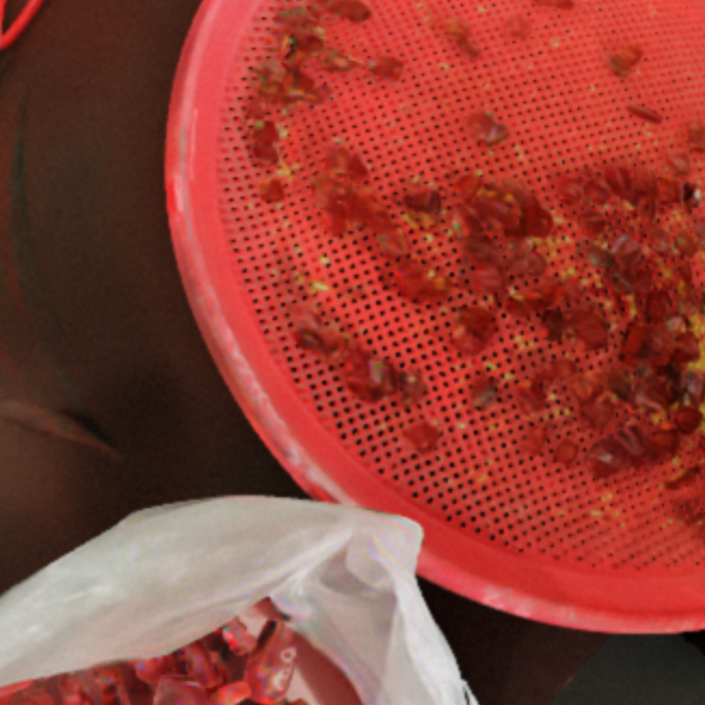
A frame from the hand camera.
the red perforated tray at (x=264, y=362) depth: 0.293 meters
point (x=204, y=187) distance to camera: 0.293 meters
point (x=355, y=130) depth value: 0.336 meters
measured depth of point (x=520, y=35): 0.329 meters
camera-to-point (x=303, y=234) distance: 0.338 meters
